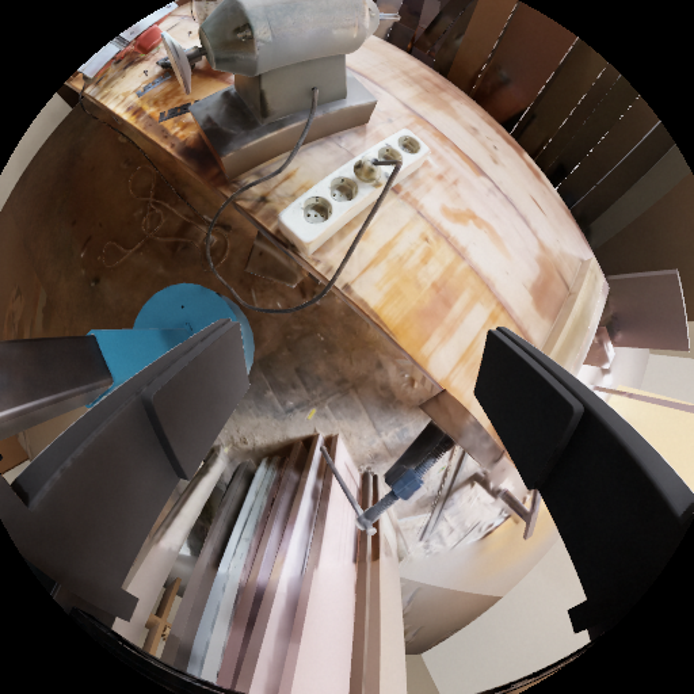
Is it the case that the pale beam at (569, 317) is closer to the camera than the white power strip at (320, 206)?
No.

Is pixel (61, 372) or pixel (213, 404) the nearer one?
Pixel (213, 404).

distance the pale beam at (569, 317) and the dark grey power cord at (286, 163)
(in inches) Round it.
22in.

